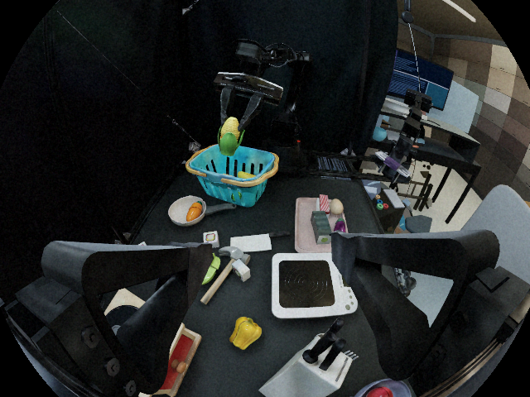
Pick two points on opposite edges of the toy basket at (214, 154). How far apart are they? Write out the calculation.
Physical size ≈ 26.0 cm
Opposite edges: (186, 162), (266, 181)
Size in the image = √((266 − 186)² + (181 − 162)²) = 82 px
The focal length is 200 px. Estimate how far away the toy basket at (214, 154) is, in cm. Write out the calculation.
Distance = focal length × physical size ÷ size in the image = 200 × 26.0 ÷ 82 = 63.4 cm
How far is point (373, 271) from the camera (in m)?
0.07
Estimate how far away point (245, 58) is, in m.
0.30
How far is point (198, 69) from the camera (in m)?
0.68
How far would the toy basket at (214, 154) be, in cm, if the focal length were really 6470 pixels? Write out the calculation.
Distance = focal length × physical size ÷ size in the image = 6470 × 26.0 ÷ 82 = 2051.5 cm
